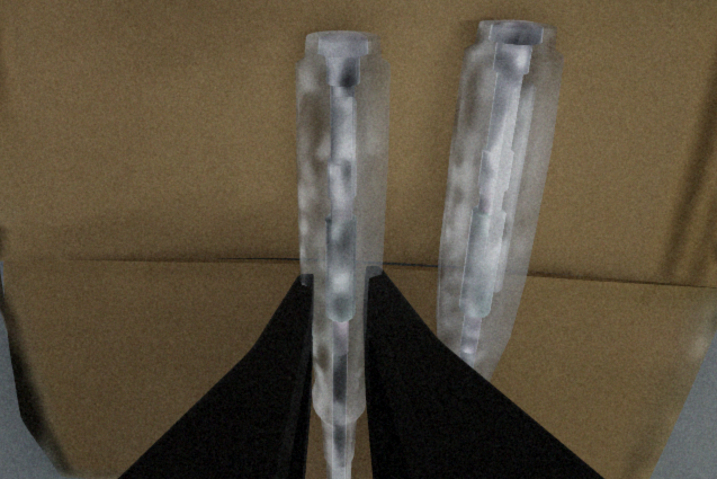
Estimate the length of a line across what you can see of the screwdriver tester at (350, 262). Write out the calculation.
True size ~ 1.6 cm
Edges: (299, 262), (382, 262)
Apparent size = 382 - 299 = 83 px
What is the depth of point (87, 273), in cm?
12.2
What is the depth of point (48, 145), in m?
0.109
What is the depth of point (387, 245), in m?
0.123
